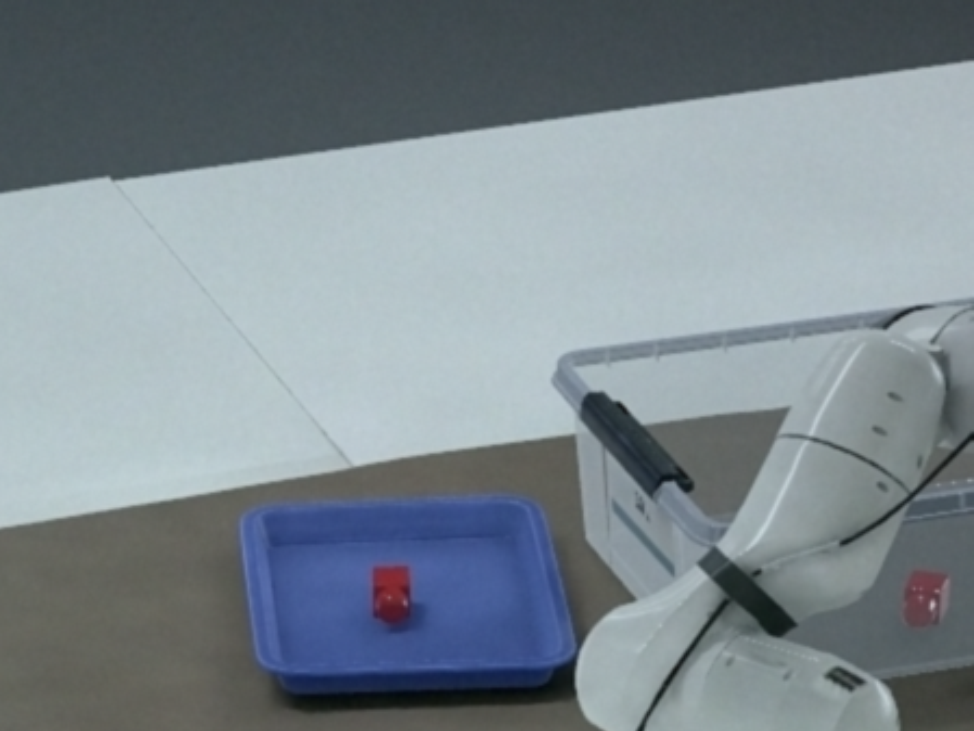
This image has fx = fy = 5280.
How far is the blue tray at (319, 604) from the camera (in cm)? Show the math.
Physical size ≈ 26.5 cm
Edge pixels: (249, 601), (561, 589)
Size in pixels = sqrt((561 - 249)^2 + (601 - 589)^2) = 312 px
Distance from the camera = focal length * physical size / size in pixels = 5280 * 26.5 / 312 = 448.5 cm
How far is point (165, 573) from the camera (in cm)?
459.6
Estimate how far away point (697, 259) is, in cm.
521.4
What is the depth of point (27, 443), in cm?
485.1
